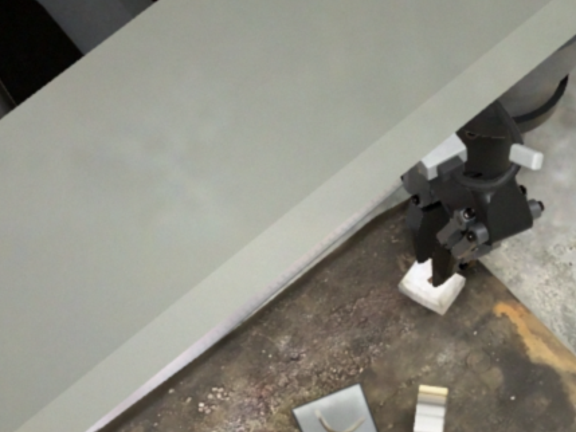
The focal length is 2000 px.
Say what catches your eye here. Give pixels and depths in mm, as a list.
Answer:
- flat grey square (351, 397): 1085 mm

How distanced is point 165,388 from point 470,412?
0.167 m

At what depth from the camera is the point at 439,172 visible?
2.773 feet

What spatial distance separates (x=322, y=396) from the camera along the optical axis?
1087mm

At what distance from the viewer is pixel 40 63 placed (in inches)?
68.69

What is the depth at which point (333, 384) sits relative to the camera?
1.094 meters

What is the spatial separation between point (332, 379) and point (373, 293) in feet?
0.182

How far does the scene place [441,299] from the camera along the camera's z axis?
3.613 ft

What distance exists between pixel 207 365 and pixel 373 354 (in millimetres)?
92

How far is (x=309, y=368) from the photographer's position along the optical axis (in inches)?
43.24

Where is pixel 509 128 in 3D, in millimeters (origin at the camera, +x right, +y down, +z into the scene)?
(92, -37, 837)

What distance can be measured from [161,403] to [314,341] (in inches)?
3.58

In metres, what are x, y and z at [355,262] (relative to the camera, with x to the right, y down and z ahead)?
(0.038, 0.026, 1.123)

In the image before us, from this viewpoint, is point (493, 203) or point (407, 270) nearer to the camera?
point (493, 203)

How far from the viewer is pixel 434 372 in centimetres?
109.1

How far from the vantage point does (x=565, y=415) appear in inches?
42.32

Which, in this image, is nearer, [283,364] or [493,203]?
[493,203]

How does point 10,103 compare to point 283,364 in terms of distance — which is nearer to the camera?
point 283,364
